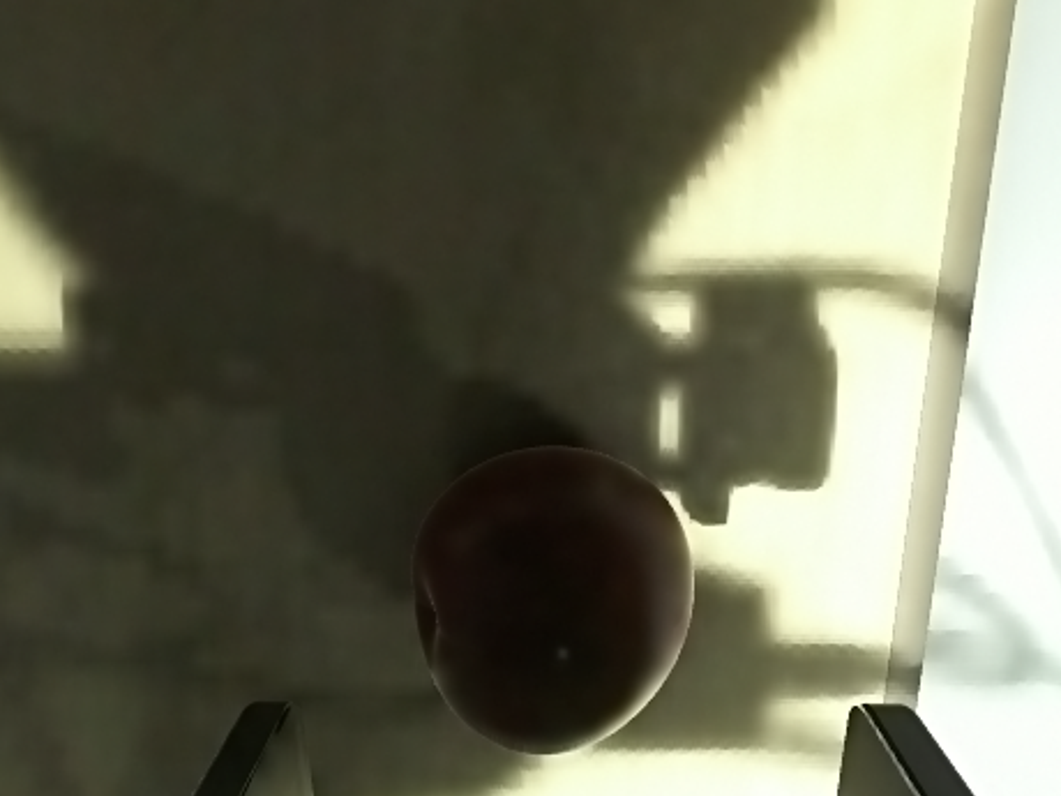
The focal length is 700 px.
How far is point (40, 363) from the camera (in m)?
0.148
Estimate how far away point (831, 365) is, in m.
0.147
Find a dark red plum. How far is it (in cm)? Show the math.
Pixel: (582, 624)
Endpoints: (536, 448), (574, 750)
Span in the image = sqrt((574 - 536)**2 + (750 - 448)**2) = 304 px
Actual span ~ 4.9 cm
Depth = focal length * actual span / span in the image = 700 * 4.9 / 304 = 11.3 cm
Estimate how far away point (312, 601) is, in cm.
16.0
